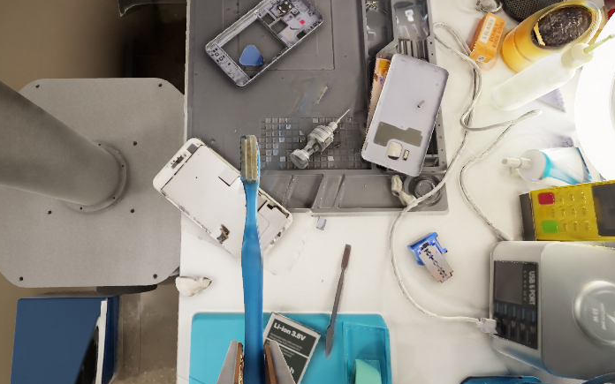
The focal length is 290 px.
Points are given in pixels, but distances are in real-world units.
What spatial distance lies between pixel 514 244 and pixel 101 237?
812 millimetres

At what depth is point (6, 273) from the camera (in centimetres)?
57.7

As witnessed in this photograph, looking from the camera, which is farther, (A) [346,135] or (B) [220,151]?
(A) [346,135]

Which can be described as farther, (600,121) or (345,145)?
(600,121)

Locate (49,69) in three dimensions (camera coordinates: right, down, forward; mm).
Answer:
(-1083, -514, 1016)

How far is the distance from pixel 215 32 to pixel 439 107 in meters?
0.290

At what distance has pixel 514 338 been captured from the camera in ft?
1.101

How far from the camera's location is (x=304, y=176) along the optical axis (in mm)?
352

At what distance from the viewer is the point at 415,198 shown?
370mm

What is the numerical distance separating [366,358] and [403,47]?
1.247 feet

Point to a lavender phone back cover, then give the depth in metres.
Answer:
(415,79), 0.391 metres

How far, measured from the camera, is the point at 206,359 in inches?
11.28

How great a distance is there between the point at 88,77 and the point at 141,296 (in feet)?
3.033

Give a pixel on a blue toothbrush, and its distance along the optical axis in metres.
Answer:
[252, 269], 0.153 metres

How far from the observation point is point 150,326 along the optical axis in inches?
37.10

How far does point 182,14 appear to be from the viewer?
118.8 cm

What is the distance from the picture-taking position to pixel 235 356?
13.0 centimetres

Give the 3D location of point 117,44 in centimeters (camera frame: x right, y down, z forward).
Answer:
(-82.2, -62.5, 110.0)

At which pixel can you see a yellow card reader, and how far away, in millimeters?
[605, 206], 351 millimeters

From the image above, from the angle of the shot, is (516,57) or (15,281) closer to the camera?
(516,57)

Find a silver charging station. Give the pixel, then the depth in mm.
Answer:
(587, 335), 322 mm
